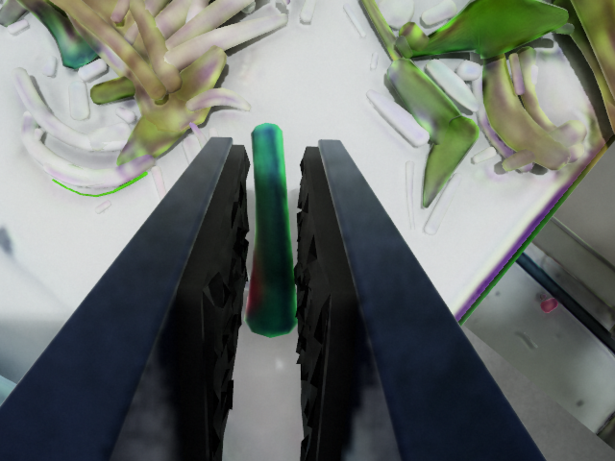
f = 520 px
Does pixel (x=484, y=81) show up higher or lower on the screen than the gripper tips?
Pixel (x=484, y=81) is higher in the picture.
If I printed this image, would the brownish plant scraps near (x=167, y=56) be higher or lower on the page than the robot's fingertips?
In the image, the brownish plant scraps near (x=167, y=56) appears higher than the robot's fingertips.
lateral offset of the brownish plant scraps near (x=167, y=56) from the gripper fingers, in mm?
My estimate is 28mm to the left.
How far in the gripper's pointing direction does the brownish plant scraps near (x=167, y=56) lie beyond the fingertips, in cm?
About 5.7cm.
